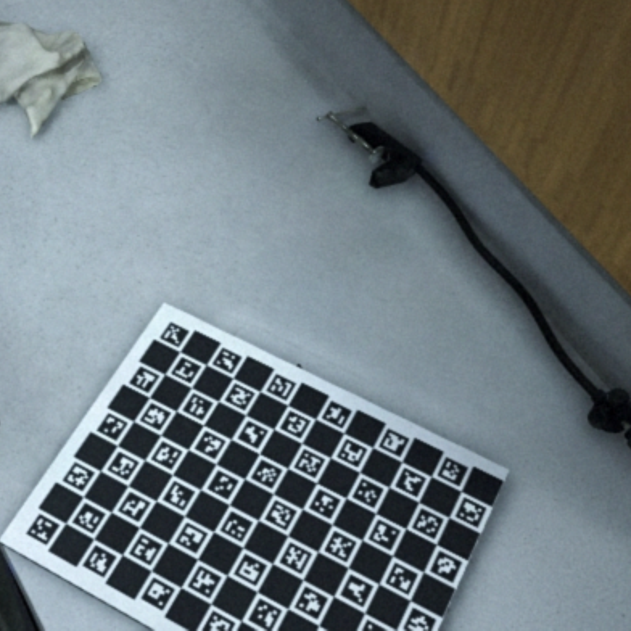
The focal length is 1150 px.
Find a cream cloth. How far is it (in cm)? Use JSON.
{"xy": [12, 50], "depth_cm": 137.4}
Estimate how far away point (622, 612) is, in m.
1.029
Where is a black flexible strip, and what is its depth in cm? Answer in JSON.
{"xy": [396, 163], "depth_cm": 131.0}
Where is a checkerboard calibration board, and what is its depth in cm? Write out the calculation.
Position in the image: (139, 501)
Edge pixels: (79, 424), (447, 608)
Size in pixels = sqrt((447 - 79)^2 + (608 - 424)^2) = 411 px
Physical size ≈ 37.5 cm
Depth = focal length * physical size / size in pixels = 1150 * 37.5 / 411 = 104.9 cm
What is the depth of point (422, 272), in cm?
125.1
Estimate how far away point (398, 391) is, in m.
1.157
